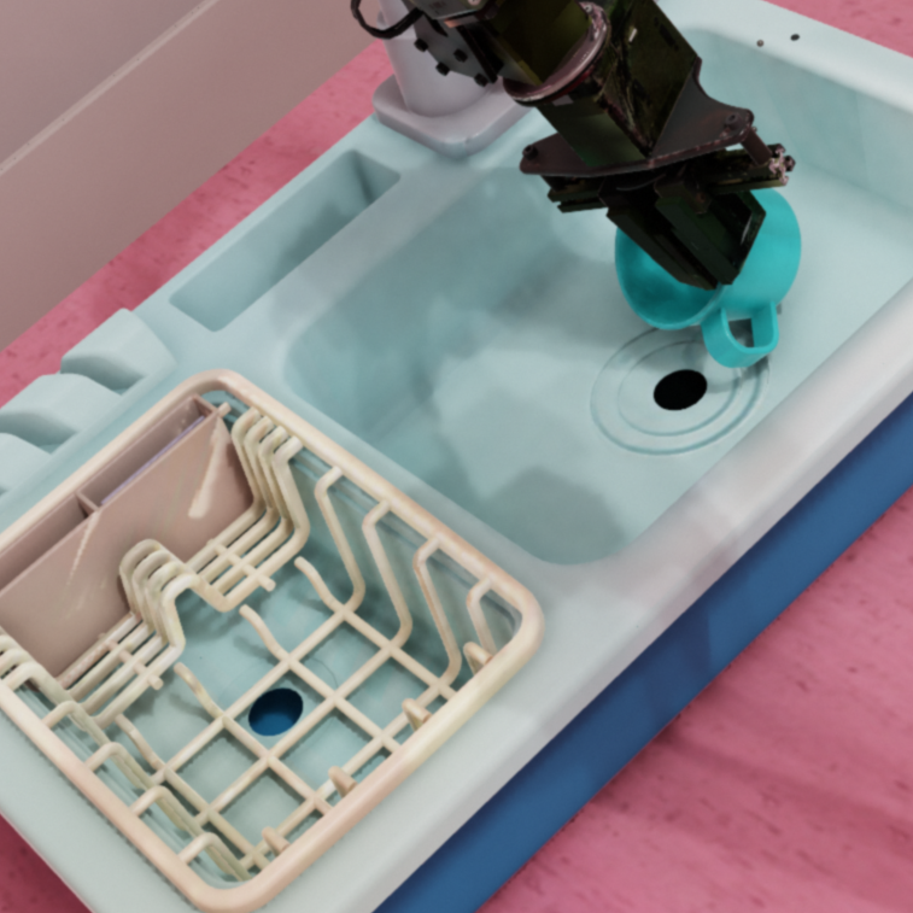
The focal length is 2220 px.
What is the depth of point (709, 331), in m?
0.798
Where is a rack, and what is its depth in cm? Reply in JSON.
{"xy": [35, 597], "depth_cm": 78.0}
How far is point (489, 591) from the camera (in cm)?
70.9
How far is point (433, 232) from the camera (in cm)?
84.5
